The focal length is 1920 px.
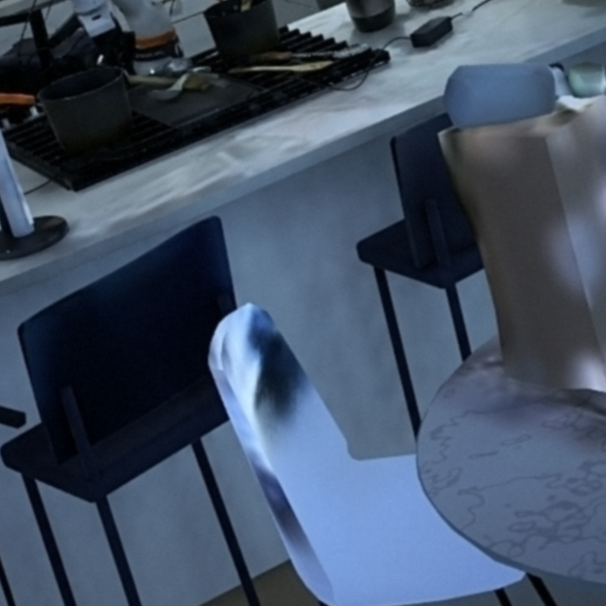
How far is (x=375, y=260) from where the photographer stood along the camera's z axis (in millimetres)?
3965

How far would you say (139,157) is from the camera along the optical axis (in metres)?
4.024

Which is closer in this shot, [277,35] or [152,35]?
[277,35]

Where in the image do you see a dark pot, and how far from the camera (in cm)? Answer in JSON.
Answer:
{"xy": [84, 103], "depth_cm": 405.9}

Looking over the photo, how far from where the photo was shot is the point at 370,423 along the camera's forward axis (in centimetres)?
425.2

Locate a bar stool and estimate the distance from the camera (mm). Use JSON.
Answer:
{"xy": [157, 395], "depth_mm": 3422}

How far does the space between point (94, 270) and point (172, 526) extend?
60.0 cm

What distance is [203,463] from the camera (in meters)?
3.825

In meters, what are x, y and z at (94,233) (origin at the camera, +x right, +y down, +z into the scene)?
(-0.402, -0.133, 3.717)

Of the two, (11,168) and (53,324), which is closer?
(53,324)

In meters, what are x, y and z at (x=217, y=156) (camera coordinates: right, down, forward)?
(-0.176, -0.302, 3.955)

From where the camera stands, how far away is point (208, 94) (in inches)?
168.66

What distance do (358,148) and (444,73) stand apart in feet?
0.797

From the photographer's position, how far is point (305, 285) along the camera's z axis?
13.422 feet

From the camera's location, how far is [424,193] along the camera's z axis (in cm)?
373.9

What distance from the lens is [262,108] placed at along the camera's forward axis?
412.1 centimetres

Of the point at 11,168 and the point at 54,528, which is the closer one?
the point at 11,168

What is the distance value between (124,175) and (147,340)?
0.724 metres

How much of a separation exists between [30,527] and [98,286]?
85.6cm
